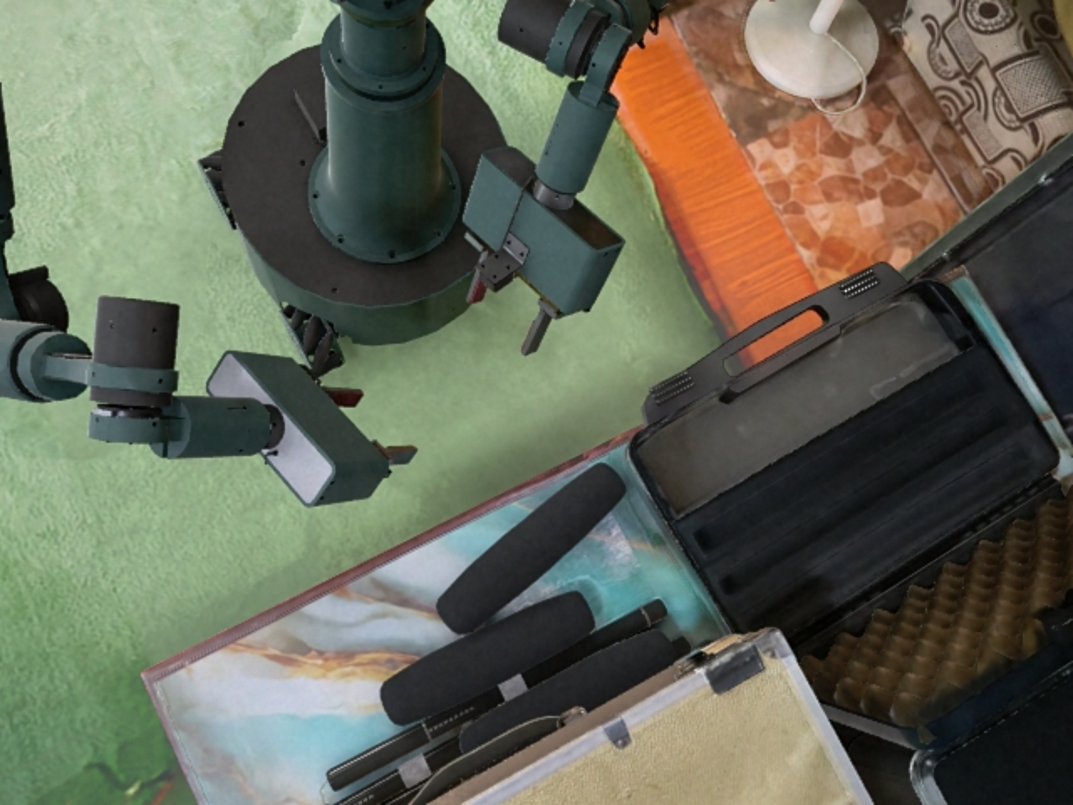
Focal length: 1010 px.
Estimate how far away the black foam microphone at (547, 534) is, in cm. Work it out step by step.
Actual span ~ 22.8 cm
Opposite edges: (443, 622), (620, 474)
Span in the image = sqrt((620 - 443)**2 + (622 - 474)**2) = 231 px
Distance from the camera = focal length * actual span / span in the image = 1010 * 22.8 / 231 = 99.7 cm
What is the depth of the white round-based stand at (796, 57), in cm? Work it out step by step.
Actual span ~ 27.6 cm
Opposite edges: (749, 57), (876, 57)
Span in the image = 876 - 749 = 127 px
Distance from the camera = focal length * actual span / span in the image = 1010 * 27.6 / 127 = 219.5 cm
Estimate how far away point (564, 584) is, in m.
1.042
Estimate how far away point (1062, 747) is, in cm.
80.0
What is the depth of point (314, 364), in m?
1.751
